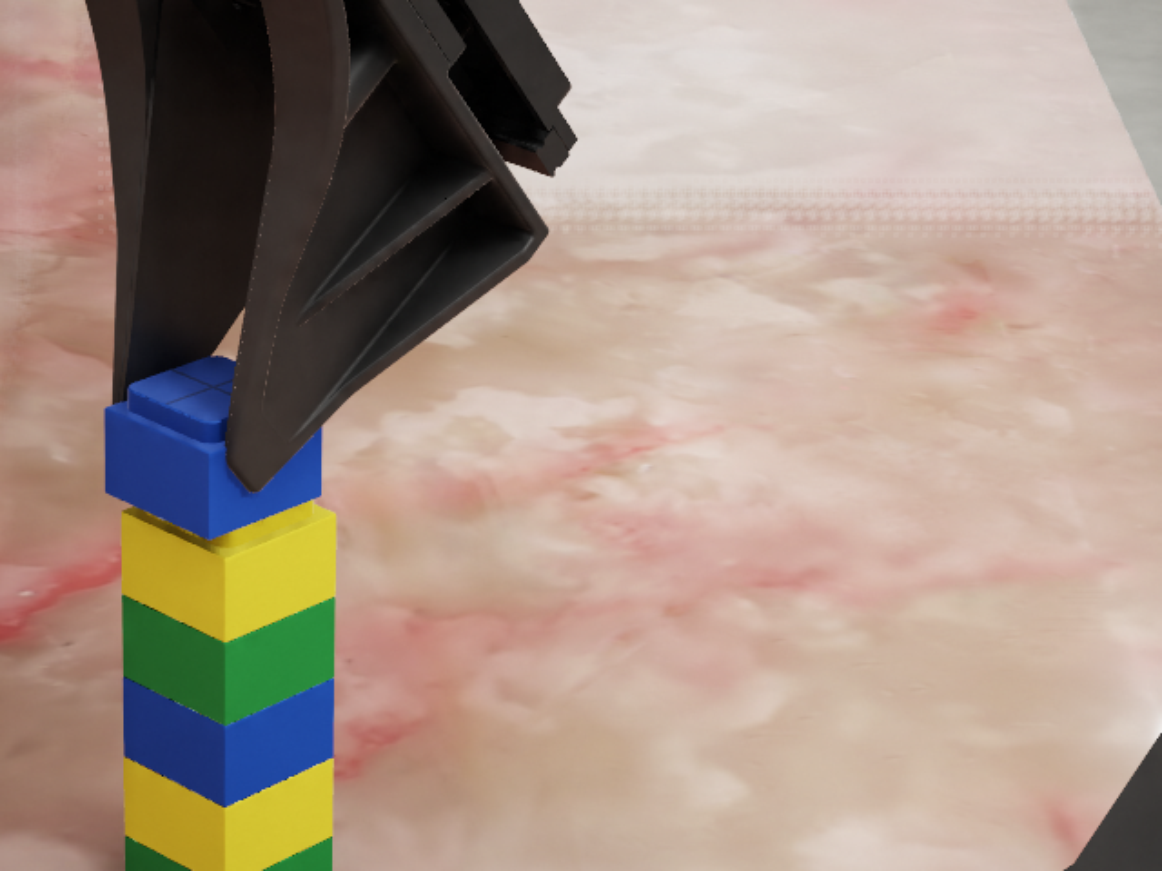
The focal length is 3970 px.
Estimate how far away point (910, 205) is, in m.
1.281
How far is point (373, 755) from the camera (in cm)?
93.0
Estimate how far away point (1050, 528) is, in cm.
105.7
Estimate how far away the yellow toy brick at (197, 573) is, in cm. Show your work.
Real span ≈ 4.4 cm
Edges: (121, 576), (335, 568)
Apparent span = sqrt((335 - 121)^2 + (576 - 568)^2) = 214 px
Depth = focal length * real span / apparent span = 3970 * 4.4 / 214 = 81.6 cm
